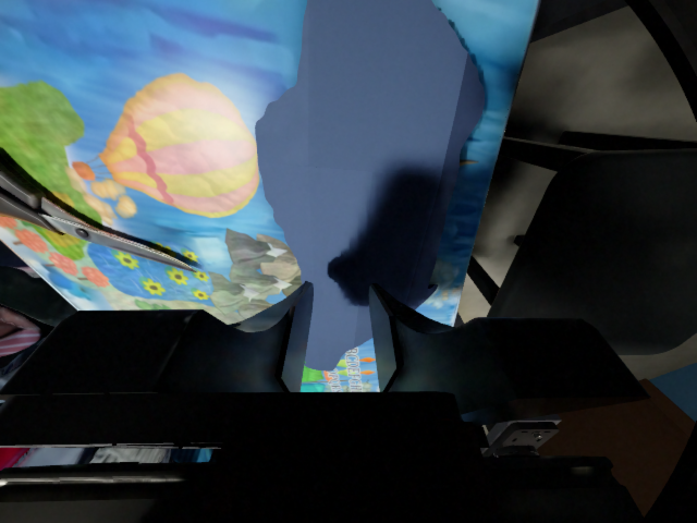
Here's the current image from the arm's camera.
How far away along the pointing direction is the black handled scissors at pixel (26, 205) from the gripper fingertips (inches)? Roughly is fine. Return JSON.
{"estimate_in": 2}
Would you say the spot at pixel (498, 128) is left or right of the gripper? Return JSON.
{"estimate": "right"}
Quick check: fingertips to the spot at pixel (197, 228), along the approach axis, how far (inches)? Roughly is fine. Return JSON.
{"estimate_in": 2}
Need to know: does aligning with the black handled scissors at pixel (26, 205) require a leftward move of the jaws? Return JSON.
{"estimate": true}
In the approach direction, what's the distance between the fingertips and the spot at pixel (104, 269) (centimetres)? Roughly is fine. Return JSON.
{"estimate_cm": 4}
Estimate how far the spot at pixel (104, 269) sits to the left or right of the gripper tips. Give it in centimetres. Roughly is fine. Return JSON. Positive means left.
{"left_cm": 22}
